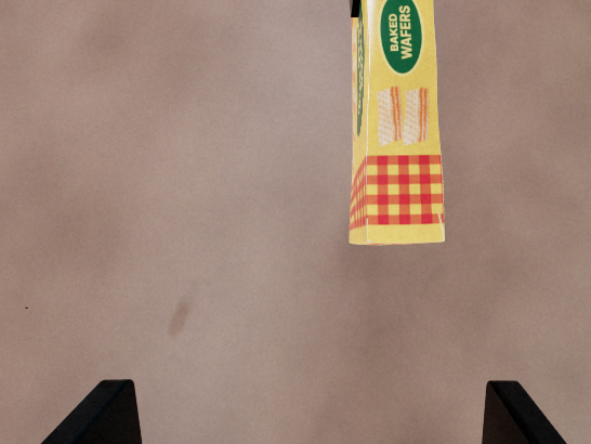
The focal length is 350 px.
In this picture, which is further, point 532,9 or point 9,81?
point 9,81

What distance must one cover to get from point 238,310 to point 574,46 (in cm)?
57.6

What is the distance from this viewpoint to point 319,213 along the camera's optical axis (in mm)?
458

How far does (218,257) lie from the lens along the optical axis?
468 millimetres

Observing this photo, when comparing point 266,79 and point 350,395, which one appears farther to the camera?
point 266,79

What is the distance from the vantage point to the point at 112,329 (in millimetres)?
477

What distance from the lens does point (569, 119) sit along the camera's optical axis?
0.43 m

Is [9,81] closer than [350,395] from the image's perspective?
No

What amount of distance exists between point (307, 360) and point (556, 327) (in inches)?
12.60

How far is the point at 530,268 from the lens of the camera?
1.398 ft

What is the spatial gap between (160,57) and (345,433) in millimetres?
546

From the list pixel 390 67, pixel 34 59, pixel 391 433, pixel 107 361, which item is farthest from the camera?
pixel 34 59

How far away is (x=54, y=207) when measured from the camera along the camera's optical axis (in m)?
0.49

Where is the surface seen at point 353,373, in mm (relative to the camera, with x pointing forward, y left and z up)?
(443, -75, -189)

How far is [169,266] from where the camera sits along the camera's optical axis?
47.4cm

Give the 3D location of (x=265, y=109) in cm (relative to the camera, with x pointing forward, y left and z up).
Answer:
(47.4, 3.8, 15.1)

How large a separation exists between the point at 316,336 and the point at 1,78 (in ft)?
1.78

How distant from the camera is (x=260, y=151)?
47.1cm

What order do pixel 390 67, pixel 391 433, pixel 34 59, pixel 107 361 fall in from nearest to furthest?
pixel 390 67, pixel 391 433, pixel 107 361, pixel 34 59

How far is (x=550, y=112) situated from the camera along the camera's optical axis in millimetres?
434

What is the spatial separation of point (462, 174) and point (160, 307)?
0.43 m

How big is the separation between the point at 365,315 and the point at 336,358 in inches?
2.56

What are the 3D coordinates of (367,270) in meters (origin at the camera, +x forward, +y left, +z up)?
(0.448, -0.095, -0.062)
